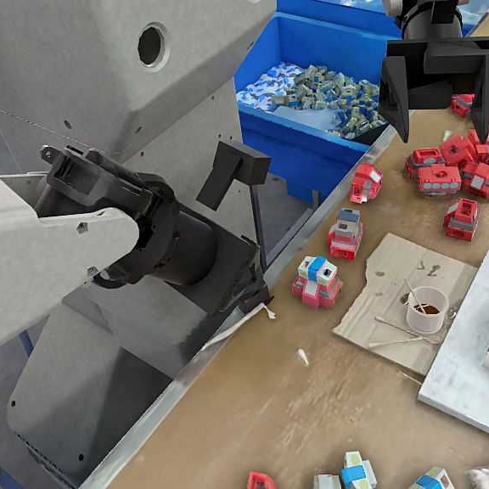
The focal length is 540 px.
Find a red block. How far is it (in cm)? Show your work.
Pixel: (429, 185)
Opposite edges: (417, 180), (460, 180)
Size in pixels = 460 − 417 = 43 px
Physical size ≈ 5.2 cm
Distance from the camera = focal length × physical size / size in pixels = 540 × 5.2 / 43 = 65.3 cm
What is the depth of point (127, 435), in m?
0.505
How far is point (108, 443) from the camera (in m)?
0.907
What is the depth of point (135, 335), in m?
0.722
